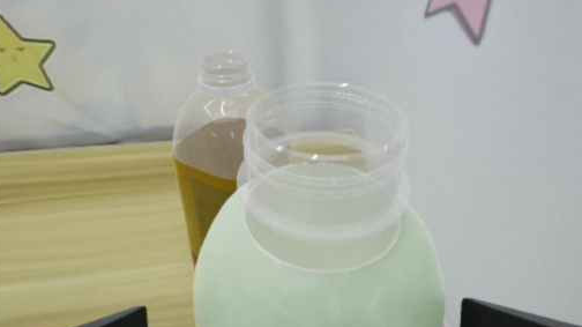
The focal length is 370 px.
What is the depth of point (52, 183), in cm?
37.9
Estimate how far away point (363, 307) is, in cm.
7.5
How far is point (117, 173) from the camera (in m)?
0.392
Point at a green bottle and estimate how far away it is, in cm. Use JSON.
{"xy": [323, 232], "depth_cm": 7.2}
